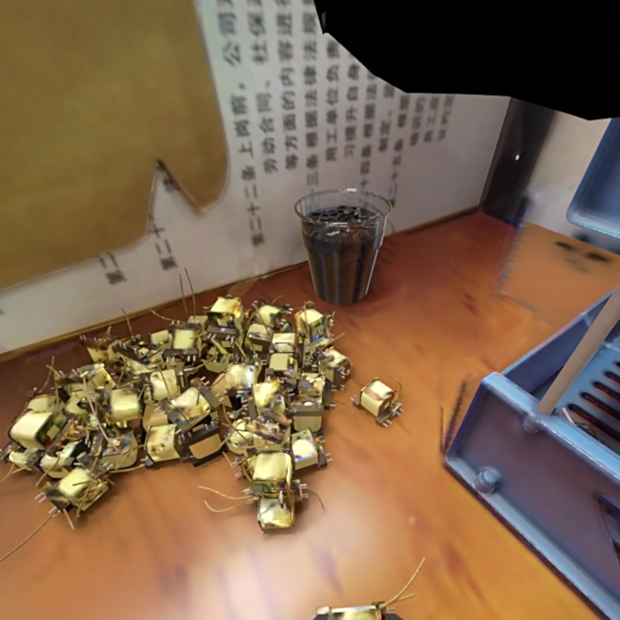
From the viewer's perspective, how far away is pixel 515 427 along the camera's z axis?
0.115 m

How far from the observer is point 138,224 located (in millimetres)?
217

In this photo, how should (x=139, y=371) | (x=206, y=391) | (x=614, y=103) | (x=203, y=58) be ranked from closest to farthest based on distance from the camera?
(x=614, y=103) < (x=206, y=391) < (x=139, y=371) < (x=203, y=58)

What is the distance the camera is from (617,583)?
0.321 ft

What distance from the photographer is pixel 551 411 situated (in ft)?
0.329

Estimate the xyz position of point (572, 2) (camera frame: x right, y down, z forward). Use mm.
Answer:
(13, -14, 18)

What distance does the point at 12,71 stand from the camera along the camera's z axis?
0.545 feet

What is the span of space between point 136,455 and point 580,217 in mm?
190

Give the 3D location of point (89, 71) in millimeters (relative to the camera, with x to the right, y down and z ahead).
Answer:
(-99, -104, 178)

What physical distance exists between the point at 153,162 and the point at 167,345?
10.2 centimetres

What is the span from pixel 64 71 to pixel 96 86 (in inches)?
0.46

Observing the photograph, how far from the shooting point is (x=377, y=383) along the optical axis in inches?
6.76

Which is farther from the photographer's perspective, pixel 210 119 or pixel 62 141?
pixel 210 119

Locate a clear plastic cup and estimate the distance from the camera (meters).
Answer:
(331,261), 0.226 meters

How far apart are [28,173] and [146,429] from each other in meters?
0.136

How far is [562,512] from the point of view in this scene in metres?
0.108

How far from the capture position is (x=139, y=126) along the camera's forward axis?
19.7 cm

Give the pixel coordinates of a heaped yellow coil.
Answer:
[272, 511]

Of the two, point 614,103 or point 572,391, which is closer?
point 614,103
